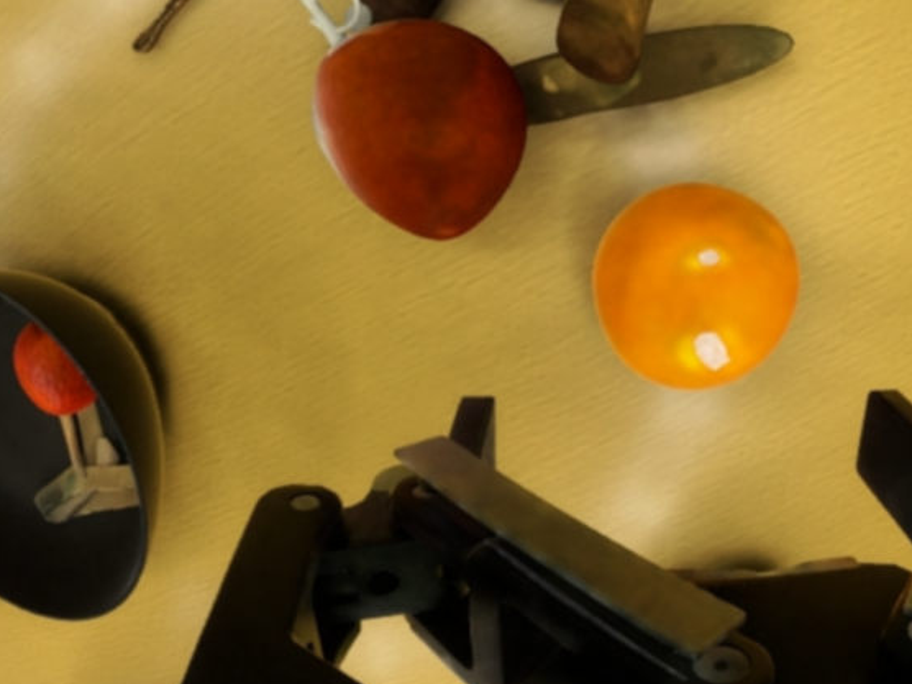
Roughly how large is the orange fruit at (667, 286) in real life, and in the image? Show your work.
Physical size ≈ 7.4 cm
Edge pixels: (592, 286), (800, 286)
Size in the image = 800 - 592 = 208 px
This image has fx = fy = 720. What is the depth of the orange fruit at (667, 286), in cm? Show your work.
Distance = focal length * physical size / size in the image = 720 * 7.4 / 208 = 25.6 cm
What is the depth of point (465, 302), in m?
0.292
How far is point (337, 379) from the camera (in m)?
0.298
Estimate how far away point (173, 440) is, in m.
0.304
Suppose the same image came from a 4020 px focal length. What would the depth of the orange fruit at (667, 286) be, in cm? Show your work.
Distance = focal length * physical size / size in the image = 4020 * 7.4 / 208 = 143.0 cm
